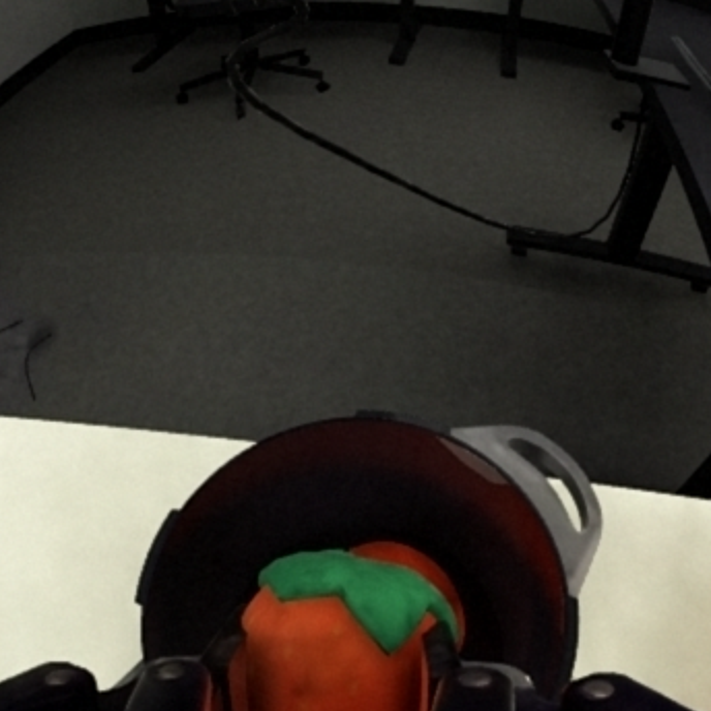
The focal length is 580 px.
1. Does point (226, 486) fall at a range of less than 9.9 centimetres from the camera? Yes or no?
No
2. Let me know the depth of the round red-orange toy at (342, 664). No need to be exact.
9 centimetres
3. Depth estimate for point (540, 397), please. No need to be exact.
124 centimetres
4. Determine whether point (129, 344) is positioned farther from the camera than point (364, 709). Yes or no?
Yes
